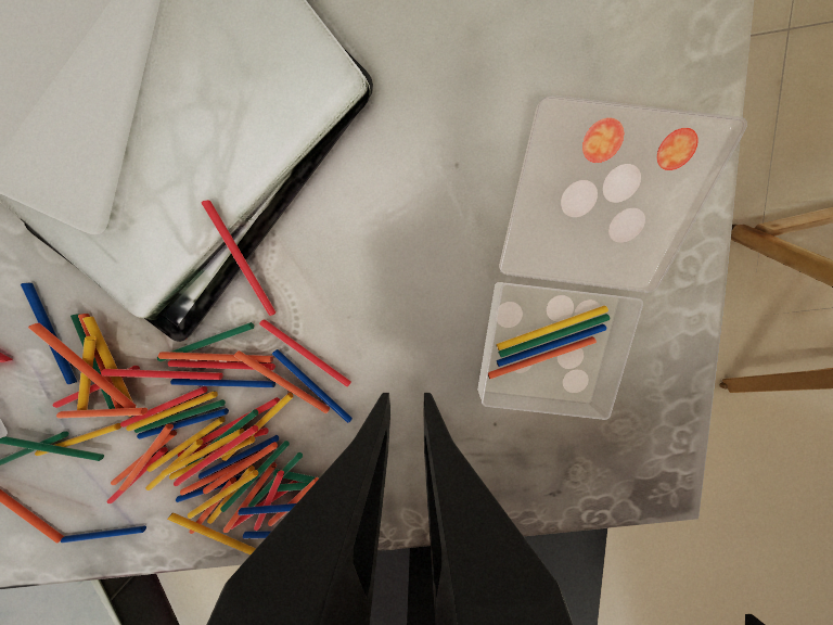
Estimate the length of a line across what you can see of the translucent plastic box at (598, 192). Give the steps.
True span: about 9.6 cm
Edges: (518, 182), (703, 206)
Span in the image = sqrt((703 - 518)^2 + (206 - 182)^2) = 187 px
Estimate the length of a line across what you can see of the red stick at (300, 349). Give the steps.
True span: about 7.4 cm
Edges: (261, 321), (349, 384)
Span in the image = sqrt((349 - 261)^2 + (384 - 321)^2) = 108 px
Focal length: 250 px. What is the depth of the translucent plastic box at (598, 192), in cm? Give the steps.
Depth = focal length * true span / span in the image = 250 * 9.6 / 187 = 12.8 cm
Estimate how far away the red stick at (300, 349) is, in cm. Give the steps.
Depth = focal length * true span / span in the image = 250 * 7.4 / 108 = 17.1 cm
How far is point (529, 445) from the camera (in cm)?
19.6
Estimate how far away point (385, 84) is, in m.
0.147
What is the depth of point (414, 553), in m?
0.453
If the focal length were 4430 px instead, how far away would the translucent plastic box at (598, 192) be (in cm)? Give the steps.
Depth = focal length * true span / span in the image = 4430 * 9.6 / 187 = 227.4 cm
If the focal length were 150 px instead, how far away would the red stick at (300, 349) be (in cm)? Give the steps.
Depth = focal length * true span / span in the image = 150 * 7.4 / 108 = 10.3 cm
